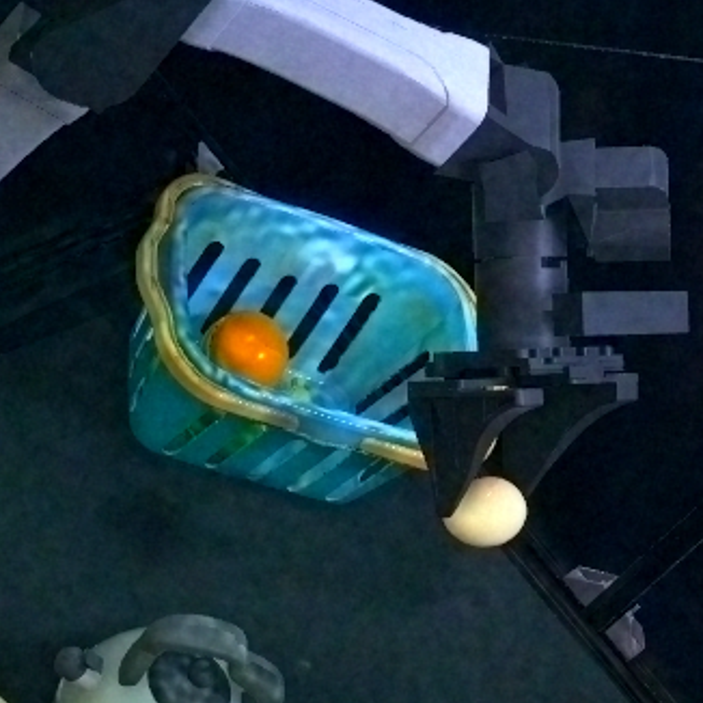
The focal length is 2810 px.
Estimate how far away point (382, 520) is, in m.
2.026
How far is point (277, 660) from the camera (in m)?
1.886
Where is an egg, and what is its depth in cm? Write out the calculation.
Location: (481, 503)
Edges: (466, 543), (513, 485)
Apparent size = sqrt((513 - 466)^2 + (543 - 485)^2) = 75 px
Physical size ≈ 4.6 cm
Depth = focal length * physical size / apparent size = 2810 * 4.6 / 75 = 172.3 cm
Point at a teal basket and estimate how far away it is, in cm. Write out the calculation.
Location: (313, 432)
Edges: (242, 478), (335, 219)
Apparent size = sqrt((335 - 242)^2 + (478 - 219)^2) = 275 px
Physical size ≈ 19.2 cm
Depth = focal length * physical size / apparent size = 2810 * 19.2 / 275 = 196.2 cm
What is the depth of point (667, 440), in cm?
200.7
